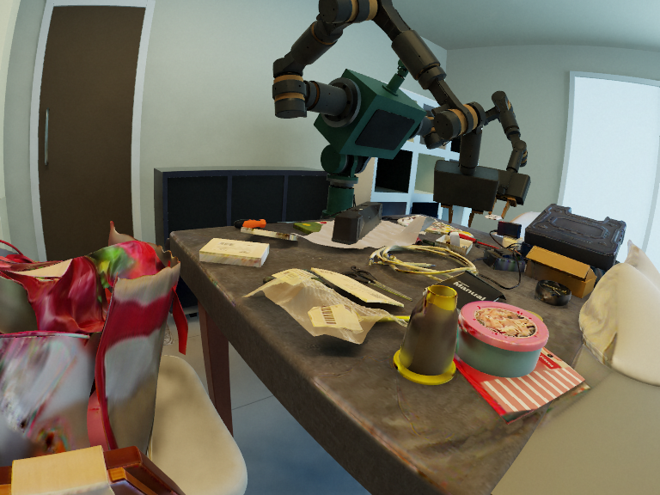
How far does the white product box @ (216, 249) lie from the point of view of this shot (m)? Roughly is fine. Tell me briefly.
0.57 metres or so.
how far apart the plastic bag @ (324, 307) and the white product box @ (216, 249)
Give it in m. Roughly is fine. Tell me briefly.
It's about 0.29 metres.
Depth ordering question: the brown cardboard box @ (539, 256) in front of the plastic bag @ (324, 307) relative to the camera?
No
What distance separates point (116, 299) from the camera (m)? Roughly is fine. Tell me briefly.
Maybe 0.30 metres.
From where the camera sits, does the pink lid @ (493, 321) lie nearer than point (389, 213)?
Yes
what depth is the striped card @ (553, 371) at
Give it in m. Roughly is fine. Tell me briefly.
I'd say 0.31 metres.
